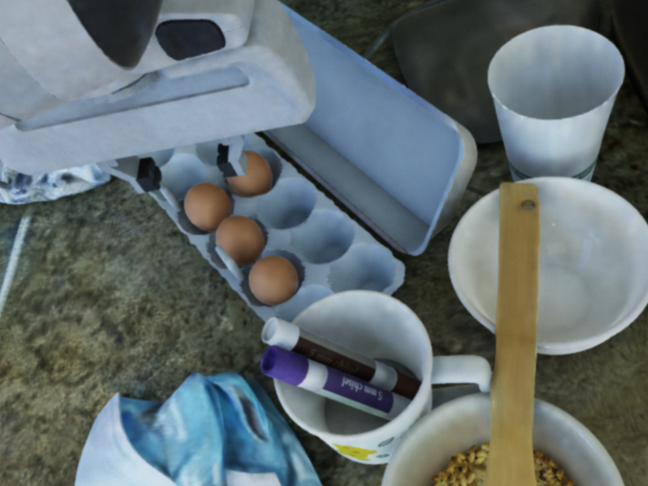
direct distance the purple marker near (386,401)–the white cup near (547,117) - 26.5 cm
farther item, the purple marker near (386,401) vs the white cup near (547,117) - the white cup
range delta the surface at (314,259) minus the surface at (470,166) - 8.5 cm
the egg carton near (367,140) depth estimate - 57.5 cm
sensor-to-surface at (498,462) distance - 39.3 cm
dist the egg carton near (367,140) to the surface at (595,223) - 18.4 cm
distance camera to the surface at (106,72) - 26.0 cm
